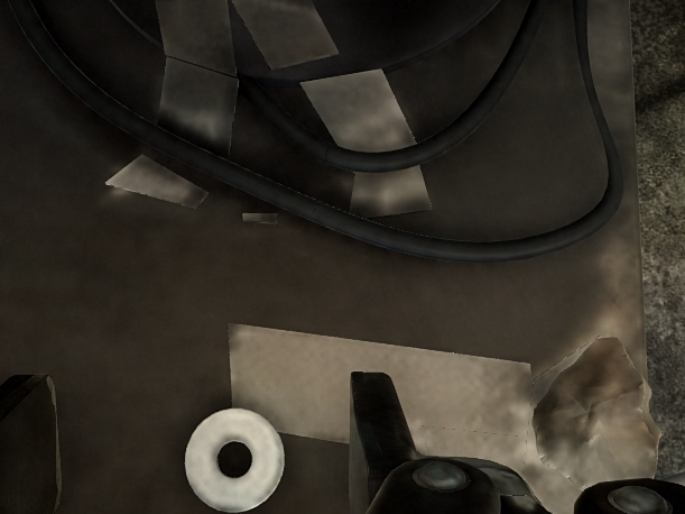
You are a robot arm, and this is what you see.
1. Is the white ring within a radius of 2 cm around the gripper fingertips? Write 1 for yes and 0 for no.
0
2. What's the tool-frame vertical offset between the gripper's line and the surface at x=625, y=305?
1.0 cm up relative to the gripper axis.
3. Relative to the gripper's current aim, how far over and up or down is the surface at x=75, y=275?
3.2 cm to the left and 1.6 cm up in the end effector's frame.
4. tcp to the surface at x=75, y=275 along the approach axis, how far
Around 4.5 cm to go.
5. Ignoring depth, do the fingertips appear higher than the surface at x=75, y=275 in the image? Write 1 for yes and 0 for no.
0.
